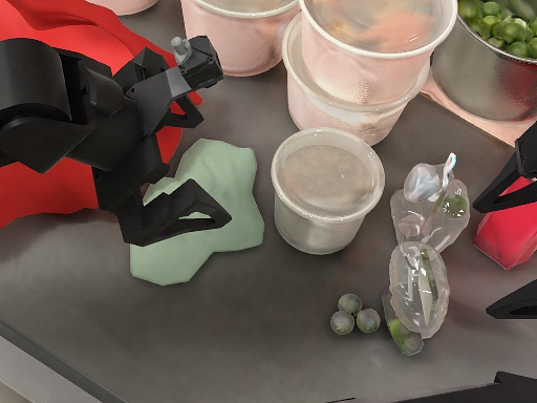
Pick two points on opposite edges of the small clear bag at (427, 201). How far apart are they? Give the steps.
Actual size ≈ 8.1 cm
Endpoints: (416, 164), (443, 249)
Size in pixels = √((443 − 416)² + (249 − 164)²) = 89 px
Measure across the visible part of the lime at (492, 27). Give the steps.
Actual size ≈ 2.5 cm
Endpoints: (478, 27), (502, 27)
Size in pixels = 502 − 478 = 24 px
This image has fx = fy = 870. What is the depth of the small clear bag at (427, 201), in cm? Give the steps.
Distance from the camera = focal length × actual size ÷ size in pixels = 870 × 8.1 ÷ 89 = 79.2 cm
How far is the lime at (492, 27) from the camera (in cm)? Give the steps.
Distance from the camera = focal length × actual size ÷ size in pixels = 870 × 2.5 ÷ 24 = 90.6 cm
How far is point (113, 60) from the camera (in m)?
0.87
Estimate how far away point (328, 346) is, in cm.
74.5
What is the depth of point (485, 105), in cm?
87.5
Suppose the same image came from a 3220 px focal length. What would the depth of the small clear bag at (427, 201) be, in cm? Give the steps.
Distance from the camera = focal length × actual size ÷ size in pixels = 3220 × 8.1 ÷ 89 = 293.1 cm
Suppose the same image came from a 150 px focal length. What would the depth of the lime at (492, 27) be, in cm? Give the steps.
Distance from the camera = focal length × actual size ÷ size in pixels = 150 × 2.5 ÷ 24 = 15.6 cm
